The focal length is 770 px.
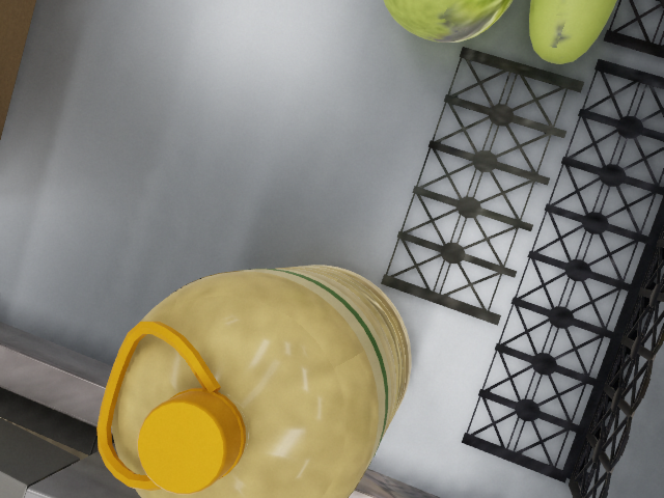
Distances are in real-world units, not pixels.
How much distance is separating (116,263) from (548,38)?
44.6 centimetres

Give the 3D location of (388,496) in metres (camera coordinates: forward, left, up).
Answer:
(0.652, -0.048, -0.209)

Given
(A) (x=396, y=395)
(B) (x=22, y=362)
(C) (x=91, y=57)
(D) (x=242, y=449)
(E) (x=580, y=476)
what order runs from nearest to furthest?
(D) (x=242, y=449) < (A) (x=396, y=395) < (E) (x=580, y=476) < (B) (x=22, y=362) < (C) (x=91, y=57)

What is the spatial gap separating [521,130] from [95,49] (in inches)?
16.42

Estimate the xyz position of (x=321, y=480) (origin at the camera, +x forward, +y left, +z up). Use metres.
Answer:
(0.423, 0.006, -0.127)

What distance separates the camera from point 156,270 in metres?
0.746

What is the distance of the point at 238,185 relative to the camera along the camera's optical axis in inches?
28.76

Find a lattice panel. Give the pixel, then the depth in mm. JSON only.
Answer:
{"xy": [470, 206], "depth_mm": 685}

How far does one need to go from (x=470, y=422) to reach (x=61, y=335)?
405mm

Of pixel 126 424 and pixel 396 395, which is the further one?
pixel 396 395

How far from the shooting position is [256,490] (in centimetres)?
41.2

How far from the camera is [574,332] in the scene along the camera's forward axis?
0.671 metres

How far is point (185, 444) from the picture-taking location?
0.374m

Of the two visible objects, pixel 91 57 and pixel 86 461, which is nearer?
pixel 86 461

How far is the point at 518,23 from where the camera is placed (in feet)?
2.234

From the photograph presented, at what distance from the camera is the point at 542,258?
67.4 centimetres

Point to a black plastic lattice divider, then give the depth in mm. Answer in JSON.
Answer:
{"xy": [632, 315], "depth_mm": 652}

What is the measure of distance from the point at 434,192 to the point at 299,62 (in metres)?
0.175

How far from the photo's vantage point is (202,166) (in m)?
0.737
